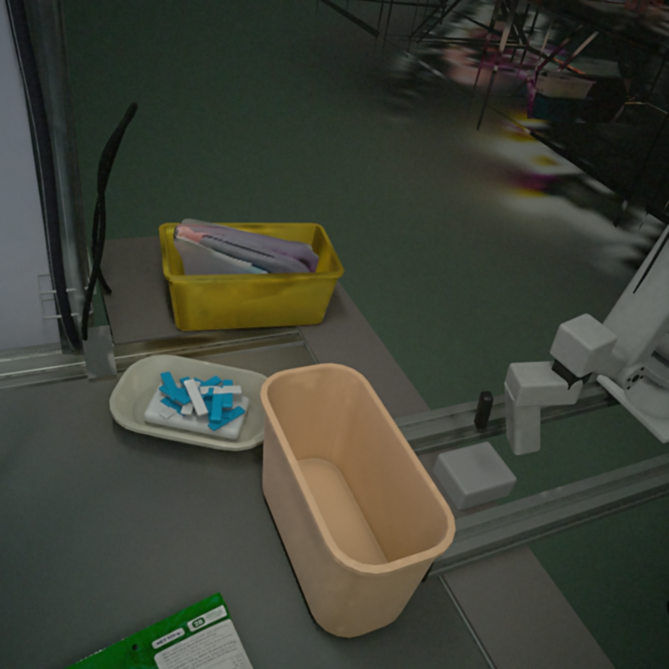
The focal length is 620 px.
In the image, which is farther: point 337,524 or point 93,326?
point 93,326

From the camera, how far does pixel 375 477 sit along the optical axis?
20.25 inches

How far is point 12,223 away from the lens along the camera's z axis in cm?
57.3

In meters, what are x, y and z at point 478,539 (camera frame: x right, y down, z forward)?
(0.119, 0.170, 0.512)

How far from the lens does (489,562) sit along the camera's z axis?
53.2cm

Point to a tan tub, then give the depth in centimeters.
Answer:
[329,426], 56.4 centimeters

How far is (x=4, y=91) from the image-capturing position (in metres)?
0.504

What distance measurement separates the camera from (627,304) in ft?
1.691

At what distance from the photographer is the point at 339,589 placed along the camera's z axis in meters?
0.414

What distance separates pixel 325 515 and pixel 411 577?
137 millimetres

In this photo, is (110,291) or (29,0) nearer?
(29,0)

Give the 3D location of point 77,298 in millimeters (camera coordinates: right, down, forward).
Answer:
(-256, -35, 616)

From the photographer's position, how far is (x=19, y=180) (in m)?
0.552

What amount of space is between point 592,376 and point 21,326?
0.632 m

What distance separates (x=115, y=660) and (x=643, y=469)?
0.495 metres

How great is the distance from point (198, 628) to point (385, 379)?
0.343m

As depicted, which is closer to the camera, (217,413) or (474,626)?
(474,626)

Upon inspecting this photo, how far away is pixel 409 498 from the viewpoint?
0.468 metres
